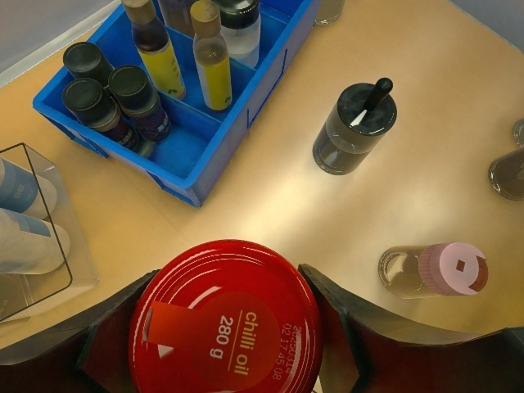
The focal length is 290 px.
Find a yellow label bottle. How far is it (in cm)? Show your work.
Position in the image: (156, 39)
Endpoints: (144, 64), (175, 54)
Apparent size = √((175 - 144)² + (64 - 54)²) = 33 px
Actual size ≈ 3.6 cm
Depth = focal length × actual size / apparent size = 290 × 3.6 / 33 = 31.6 cm
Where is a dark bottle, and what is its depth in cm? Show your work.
Position in the image: (155, 129)
Endpoints: (134, 124), (163, 110)
Apparent size = √((163 - 134)² + (124 - 110)²) = 32 px
Actual size ≈ 3.8 cm
Depth = focal length × actual size / apparent size = 290 × 3.8 / 32 = 34.4 cm
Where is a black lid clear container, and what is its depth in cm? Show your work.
Position in the image: (375, 111)
Endpoints: (334, 106), (378, 143)
Apparent size = √((378 - 334)² + (143 - 106)²) = 57 px
Actual size ≈ 6.1 cm
Depth = focal length × actual size / apparent size = 290 × 6.1 / 57 = 31.0 cm
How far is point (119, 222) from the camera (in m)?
0.358
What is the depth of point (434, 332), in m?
0.062
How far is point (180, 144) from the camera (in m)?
0.384
